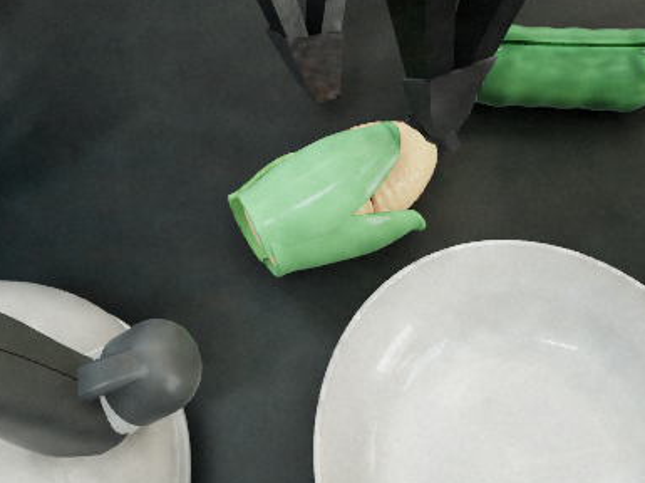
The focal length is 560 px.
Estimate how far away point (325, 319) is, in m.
0.20
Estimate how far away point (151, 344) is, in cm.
12.8
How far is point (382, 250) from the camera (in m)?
0.21
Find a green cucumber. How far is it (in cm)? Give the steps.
Position in the image: (573, 57)
Edges: (582, 108), (584, 28)
Apparent size = √((584 - 582)² + (108 - 28)²) = 80 px
True size ≈ 3.2 cm
Distance from the camera = focal length · true size / apparent size = 560 · 3.2 / 80 = 22.4 cm
